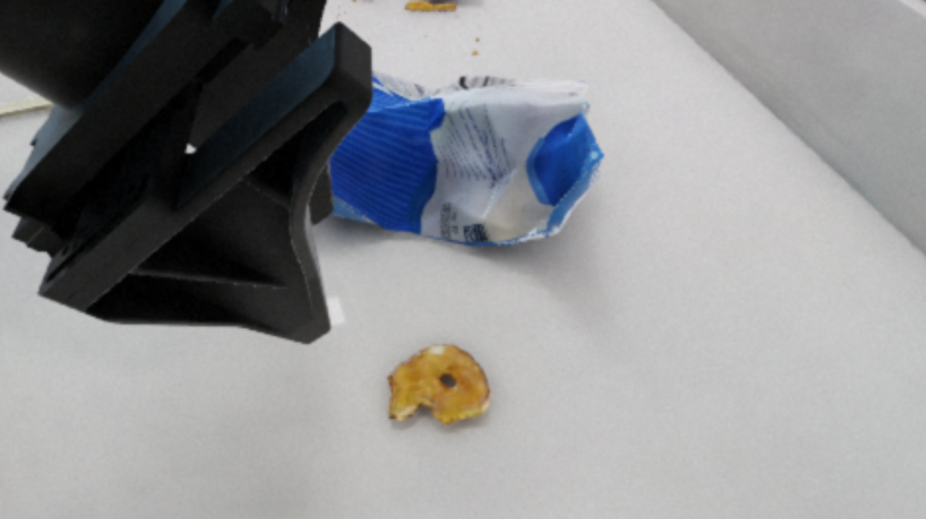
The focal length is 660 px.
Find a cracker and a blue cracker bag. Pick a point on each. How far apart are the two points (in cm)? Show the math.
Cracker: pixel (413, 372), depth ~ 27.2 cm
Blue cracker bag: pixel (537, 140), depth ~ 32.4 cm
Difference in the image plane ~ 11.8 cm
Depth difference = 32.4 - 27.2 = 5.2 cm
Straight-line distance = sqrt(difference in the image plane**2 + depth difference**2) = sqrt(11.8**2 + 5.2**2) = 12.9 cm
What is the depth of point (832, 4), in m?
0.406
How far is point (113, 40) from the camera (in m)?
0.139
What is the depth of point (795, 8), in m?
0.431
